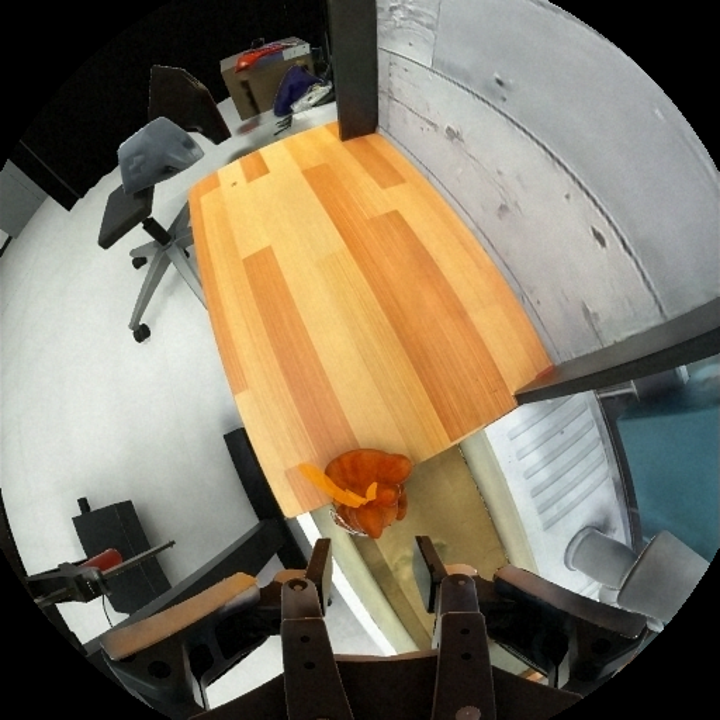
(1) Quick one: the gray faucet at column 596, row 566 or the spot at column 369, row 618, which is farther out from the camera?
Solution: The spot at column 369, row 618
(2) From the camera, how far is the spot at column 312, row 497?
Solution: Approximately 187 mm
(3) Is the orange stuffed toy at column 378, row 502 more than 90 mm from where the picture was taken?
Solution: Yes
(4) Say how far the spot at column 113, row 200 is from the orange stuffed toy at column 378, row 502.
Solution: Approximately 1041 mm
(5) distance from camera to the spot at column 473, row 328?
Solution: Approximately 207 mm
